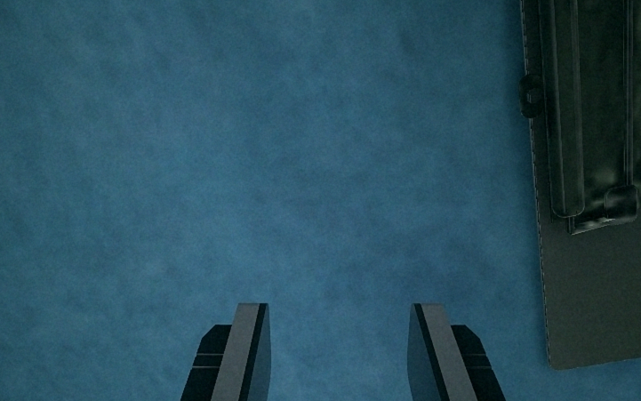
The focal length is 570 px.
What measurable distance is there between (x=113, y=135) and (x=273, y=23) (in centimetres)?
6.5

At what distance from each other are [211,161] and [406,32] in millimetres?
76

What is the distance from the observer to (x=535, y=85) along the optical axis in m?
0.177

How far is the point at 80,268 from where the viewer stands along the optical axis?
0.213 m

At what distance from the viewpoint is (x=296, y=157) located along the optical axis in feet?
0.632

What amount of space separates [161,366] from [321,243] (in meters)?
0.086

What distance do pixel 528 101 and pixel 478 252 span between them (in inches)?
2.25

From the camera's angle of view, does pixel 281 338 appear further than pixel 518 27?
Yes

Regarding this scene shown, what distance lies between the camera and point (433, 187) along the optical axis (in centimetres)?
19.6

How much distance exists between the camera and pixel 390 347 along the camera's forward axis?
22.5cm

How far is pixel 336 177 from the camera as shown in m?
0.195

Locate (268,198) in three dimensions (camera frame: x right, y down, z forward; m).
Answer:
(-0.018, -0.001, 0.199)

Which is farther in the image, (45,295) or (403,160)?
(45,295)

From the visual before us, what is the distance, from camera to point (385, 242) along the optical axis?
20.6 cm

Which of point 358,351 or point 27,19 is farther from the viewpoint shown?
point 358,351

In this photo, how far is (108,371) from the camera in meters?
0.233

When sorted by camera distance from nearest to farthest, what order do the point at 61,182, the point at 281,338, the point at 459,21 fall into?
the point at 459,21 < the point at 61,182 < the point at 281,338

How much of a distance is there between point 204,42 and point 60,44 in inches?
1.77

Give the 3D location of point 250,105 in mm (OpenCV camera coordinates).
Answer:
(-23, -31, 186)

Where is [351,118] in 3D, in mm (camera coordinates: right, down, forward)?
(10, -27, 187)

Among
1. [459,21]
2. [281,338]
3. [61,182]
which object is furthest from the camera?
[281,338]

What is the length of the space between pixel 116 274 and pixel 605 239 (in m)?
0.176

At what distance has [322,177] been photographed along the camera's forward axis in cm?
19.6
